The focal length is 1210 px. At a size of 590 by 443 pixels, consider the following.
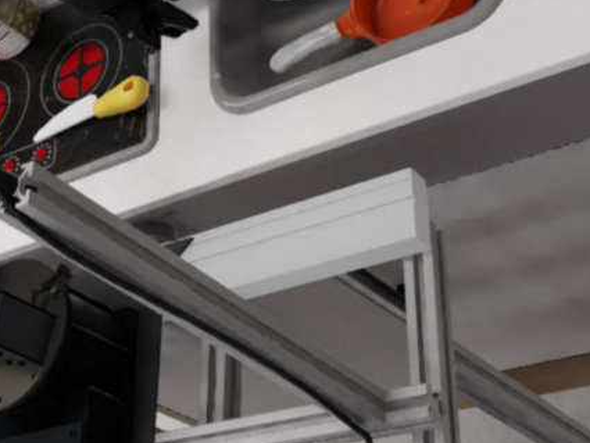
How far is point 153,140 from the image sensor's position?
0.928m

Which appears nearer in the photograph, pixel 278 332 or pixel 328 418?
pixel 278 332

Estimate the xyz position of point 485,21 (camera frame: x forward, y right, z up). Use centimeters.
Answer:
(80.4, 12.4, 13.1)

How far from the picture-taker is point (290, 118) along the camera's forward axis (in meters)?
0.865

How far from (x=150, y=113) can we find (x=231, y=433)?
294mm

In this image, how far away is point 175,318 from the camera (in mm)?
566

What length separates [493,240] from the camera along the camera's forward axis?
3.268ft

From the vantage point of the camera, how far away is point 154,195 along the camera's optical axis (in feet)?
2.989

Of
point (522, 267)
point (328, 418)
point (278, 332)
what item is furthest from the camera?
point (522, 267)

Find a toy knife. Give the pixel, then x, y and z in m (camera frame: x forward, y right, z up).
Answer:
[111,102], at (0.938, -0.144, 0.094)

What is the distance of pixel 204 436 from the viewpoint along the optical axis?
75.8cm

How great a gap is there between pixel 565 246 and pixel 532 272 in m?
0.054

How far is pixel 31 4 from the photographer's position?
3.465ft

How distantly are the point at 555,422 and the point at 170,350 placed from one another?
17.93 inches

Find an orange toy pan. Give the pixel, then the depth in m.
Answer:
(411, 2), 0.900 m

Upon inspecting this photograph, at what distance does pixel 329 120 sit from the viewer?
84.5cm

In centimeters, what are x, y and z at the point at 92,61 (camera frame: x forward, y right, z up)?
(100.0, -17.0, 13.4)

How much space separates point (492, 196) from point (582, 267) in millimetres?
162
